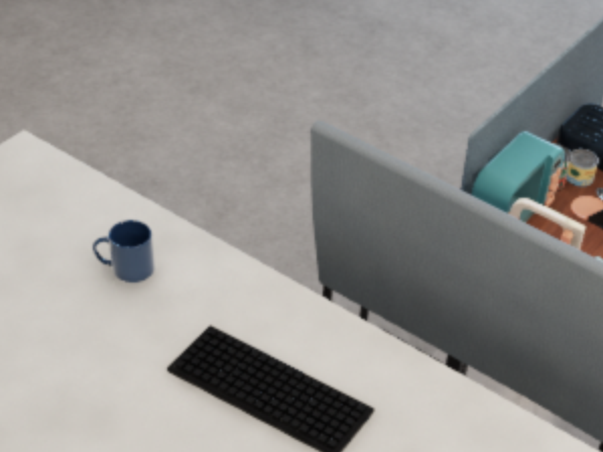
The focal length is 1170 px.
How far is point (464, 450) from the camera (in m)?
2.06
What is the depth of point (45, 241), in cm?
229.7
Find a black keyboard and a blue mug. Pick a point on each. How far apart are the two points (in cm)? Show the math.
Black keyboard: pixel (289, 410), depth ≈ 204.9 cm
Blue mug: pixel (126, 235), depth ≈ 224.5 cm
Difference in the image plane ≈ 47.2 cm
Depth difference = 224.5 - 204.9 = 19.6 cm
Total distance = sqrt(difference in the image plane^2 + depth difference^2) = sqrt(47.2^2 + 19.6^2) = 51.1 cm
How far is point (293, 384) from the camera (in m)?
2.09
